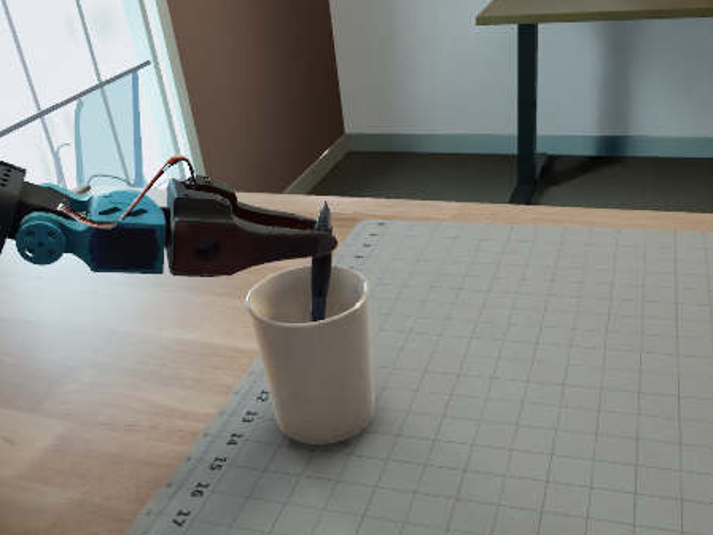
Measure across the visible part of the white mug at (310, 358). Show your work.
Real span ~ 12.1 cm
Edges: (306, 266), (315, 444)
Span in pixels = sqrt((315 - 306)**2 + (444 - 266)**2) = 178 px
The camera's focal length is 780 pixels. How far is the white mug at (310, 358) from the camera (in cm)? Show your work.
Depth = focal length * real span / span in pixels = 780 * 12.1 / 178 = 53.0 cm
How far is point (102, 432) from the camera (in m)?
0.567
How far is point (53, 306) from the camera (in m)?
0.743
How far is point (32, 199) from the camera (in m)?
0.422
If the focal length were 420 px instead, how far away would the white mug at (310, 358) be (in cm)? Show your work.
Depth = focal length * real span / span in pixels = 420 * 12.1 / 178 = 28.6 cm
